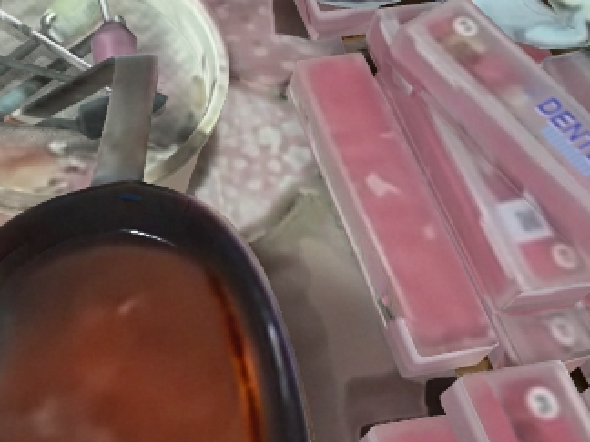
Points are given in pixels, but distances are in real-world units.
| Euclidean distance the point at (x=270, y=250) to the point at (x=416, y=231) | 3.8 cm |
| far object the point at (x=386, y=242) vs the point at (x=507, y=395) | the point at (x=386, y=242) |
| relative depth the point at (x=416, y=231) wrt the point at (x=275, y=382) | 10.4 cm |
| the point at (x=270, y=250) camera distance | 21.8 cm |
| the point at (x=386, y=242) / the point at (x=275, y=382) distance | 10.5 cm |
